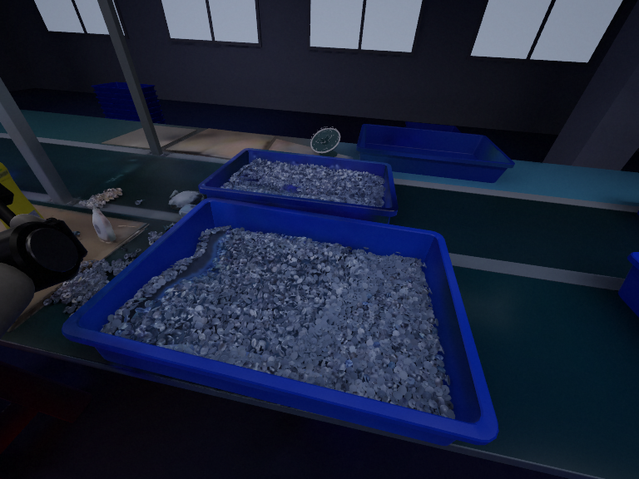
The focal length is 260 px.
Question: Distance of pixel (209, 327) from camera < 30 inches?
Answer: yes

Question: Distance of pixel (58, 196) from camera < 50 inches?
Answer: yes

Question: Distance of pixel (629, 450) from camera < 30 inches?
Answer: yes

Question: Distance of pixel (225, 441) from camera < 23 inches?
Answer: no

Question: Distance of pixel (7, 116) from camera < 20 inches?
Answer: no

